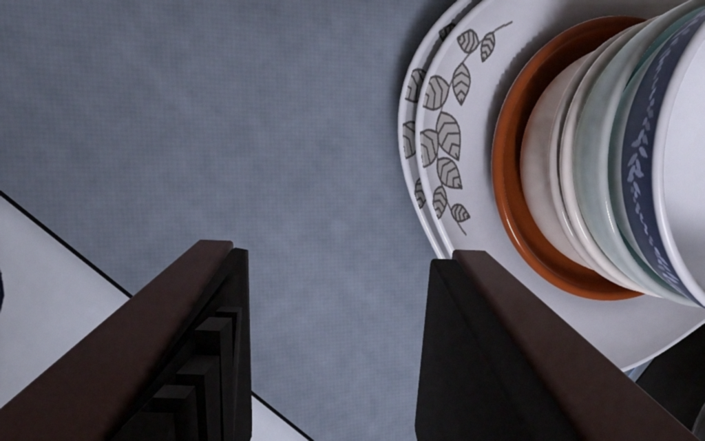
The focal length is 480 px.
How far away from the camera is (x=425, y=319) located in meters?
0.062

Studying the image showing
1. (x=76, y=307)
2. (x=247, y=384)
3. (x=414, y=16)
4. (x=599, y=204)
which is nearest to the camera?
(x=247, y=384)

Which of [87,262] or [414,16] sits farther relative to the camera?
[414,16]

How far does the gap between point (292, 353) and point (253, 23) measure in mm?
161

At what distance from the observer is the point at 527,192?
22.5cm

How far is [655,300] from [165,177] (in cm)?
26.4

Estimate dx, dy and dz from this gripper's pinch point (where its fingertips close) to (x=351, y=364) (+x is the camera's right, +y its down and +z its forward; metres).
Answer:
(0.001, 0.060, 0.193)

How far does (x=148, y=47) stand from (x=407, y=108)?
118 mm

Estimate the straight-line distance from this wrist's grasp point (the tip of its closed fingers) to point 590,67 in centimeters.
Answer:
18.3

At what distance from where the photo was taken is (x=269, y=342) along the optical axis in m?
0.243

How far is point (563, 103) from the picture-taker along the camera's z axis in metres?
0.196

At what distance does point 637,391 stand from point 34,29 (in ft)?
0.802

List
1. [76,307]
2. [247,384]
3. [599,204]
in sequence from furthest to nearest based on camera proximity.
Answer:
[76,307]
[599,204]
[247,384]

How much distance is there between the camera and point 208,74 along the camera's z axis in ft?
0.725

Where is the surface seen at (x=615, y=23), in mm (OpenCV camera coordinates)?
(126, -94, 231)

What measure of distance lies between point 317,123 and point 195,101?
5.7cm

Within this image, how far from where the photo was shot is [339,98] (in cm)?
23.8

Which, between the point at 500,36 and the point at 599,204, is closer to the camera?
the point at 599,204

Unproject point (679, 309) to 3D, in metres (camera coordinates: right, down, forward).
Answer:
(0.178, 0.048, 0.263)

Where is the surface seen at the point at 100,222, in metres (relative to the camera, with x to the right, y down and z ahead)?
(-0.112, 0.001, 0.215)

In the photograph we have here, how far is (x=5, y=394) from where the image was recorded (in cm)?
21.5

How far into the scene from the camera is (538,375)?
3.5 cm

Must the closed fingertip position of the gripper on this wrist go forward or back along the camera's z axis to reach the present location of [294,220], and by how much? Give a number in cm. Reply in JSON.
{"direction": "forward", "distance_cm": 17.6}

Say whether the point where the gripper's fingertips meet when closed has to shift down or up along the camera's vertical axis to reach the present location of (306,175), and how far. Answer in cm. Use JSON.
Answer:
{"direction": "up", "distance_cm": 3.8}

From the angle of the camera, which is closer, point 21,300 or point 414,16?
point 21,300

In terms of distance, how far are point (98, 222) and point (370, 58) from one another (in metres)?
0.148

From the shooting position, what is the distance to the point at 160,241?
22.4 cm
